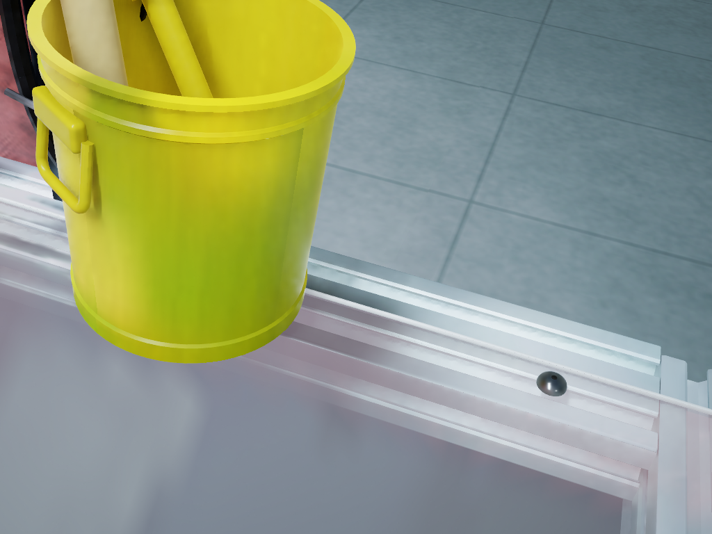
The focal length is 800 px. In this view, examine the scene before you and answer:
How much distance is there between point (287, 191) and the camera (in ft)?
0.830

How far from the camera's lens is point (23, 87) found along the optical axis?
0.320 metres

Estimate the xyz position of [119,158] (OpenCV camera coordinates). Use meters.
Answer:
(-0.068, -0.031, 0.231)

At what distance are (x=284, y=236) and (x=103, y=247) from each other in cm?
5.8

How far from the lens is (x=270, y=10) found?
29.0 cm

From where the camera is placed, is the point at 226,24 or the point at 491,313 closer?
the point at 226,24

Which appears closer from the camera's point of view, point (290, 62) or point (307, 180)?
point (307, 180)

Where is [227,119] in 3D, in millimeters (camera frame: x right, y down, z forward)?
(-36, -41, 221)

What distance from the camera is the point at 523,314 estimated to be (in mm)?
335

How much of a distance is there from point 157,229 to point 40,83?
134mm

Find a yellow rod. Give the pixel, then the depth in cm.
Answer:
(190, 75), 28.0 cm

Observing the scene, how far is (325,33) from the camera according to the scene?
10.84 inches

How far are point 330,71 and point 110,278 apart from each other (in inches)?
3.95

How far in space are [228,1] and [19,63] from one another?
0.090 m

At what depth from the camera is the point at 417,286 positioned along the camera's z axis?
1.122ft

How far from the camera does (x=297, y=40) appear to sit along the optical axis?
11.38 inches

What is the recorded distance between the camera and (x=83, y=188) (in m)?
0.237

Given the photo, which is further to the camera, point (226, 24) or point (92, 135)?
point (226, 24)
